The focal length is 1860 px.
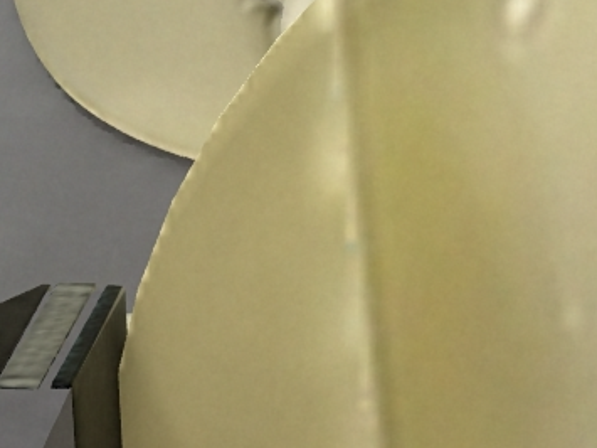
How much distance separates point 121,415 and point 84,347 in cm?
1.3

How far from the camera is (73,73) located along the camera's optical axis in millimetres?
319

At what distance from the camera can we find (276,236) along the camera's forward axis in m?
0.130

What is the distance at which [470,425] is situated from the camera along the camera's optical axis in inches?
5.06

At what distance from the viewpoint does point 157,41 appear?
12.62 inches

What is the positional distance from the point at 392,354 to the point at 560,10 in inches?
1.02

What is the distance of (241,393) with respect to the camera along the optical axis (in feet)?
0.435

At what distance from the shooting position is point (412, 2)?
0.412ft

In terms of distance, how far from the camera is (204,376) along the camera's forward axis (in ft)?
0.438

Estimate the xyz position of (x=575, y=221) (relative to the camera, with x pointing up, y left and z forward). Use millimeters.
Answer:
(0, -19, 124)

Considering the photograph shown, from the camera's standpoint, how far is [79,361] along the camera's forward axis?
122 millimetres

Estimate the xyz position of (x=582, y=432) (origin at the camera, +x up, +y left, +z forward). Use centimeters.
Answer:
(-1.4, -2.0, 12.8)

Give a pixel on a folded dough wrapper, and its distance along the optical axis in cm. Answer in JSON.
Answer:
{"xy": [421, 336], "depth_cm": 12.7}
